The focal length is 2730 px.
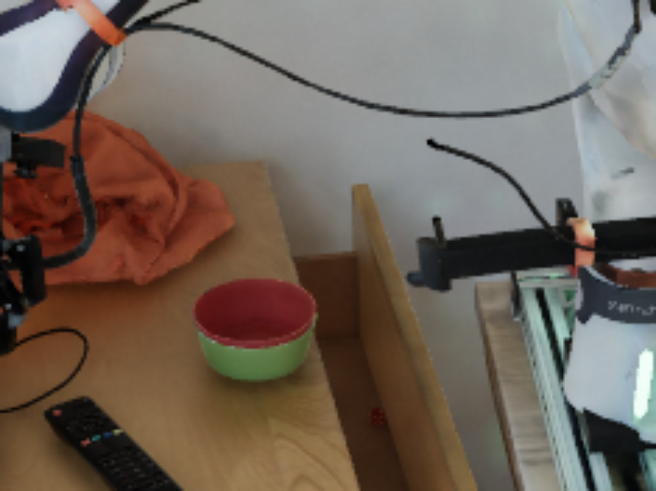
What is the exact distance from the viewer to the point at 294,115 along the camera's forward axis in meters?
3.075

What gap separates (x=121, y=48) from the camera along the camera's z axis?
2311mm

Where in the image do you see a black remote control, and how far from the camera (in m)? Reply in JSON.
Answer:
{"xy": [99, 453], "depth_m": 2.472}

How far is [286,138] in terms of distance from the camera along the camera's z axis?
308.7 cm

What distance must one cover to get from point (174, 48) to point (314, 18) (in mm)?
157

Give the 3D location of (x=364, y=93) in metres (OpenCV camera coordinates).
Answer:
(0.041, -0.171, 3.074)

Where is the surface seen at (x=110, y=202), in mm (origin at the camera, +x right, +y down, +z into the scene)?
(-225, -45, 2827)

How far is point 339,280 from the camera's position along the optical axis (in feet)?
10.064

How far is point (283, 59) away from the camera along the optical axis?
3.039 m

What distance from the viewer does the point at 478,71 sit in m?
3.081

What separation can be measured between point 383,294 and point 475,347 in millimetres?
400

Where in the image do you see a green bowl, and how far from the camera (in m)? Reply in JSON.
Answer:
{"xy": [244, 364], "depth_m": 2.596}

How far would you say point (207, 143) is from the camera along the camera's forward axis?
121.12 inches

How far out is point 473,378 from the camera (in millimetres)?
3284
